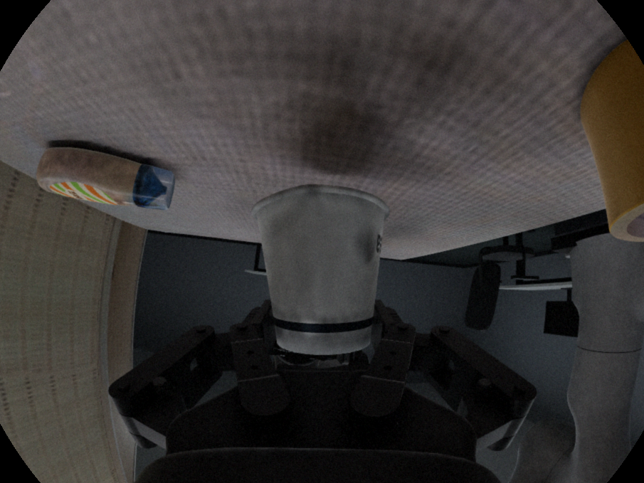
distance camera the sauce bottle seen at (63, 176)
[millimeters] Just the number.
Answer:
123
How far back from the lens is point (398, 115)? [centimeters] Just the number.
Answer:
11.2
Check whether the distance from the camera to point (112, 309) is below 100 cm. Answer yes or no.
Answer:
Yes.
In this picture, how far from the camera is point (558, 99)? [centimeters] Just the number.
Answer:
6.5
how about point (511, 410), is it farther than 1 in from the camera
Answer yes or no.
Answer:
Yes.
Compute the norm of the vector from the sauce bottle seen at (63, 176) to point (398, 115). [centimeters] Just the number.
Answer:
24.6
